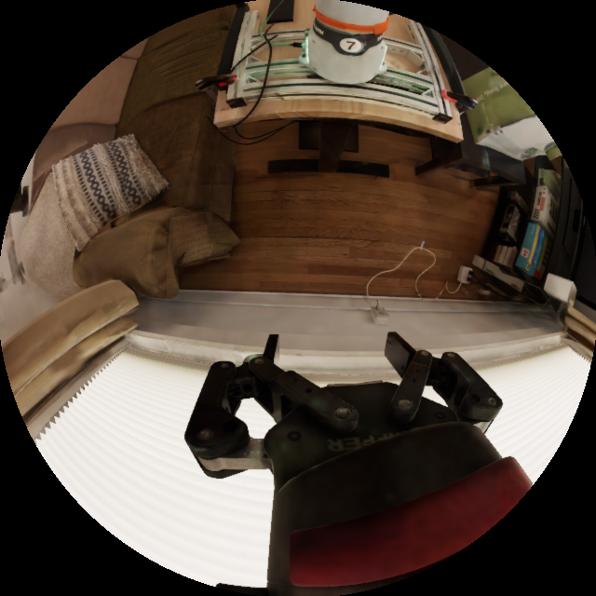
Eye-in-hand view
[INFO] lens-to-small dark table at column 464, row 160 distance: 51 centimeters
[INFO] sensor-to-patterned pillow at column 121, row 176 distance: 49 centimeters
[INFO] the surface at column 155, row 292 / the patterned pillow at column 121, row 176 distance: 52 centimeters
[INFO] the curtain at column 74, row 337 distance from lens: 27 centimeters
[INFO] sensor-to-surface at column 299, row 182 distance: 100 centimeters
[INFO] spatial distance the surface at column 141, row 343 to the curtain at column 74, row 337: 23 centimeters
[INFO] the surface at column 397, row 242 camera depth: 106 centimeters
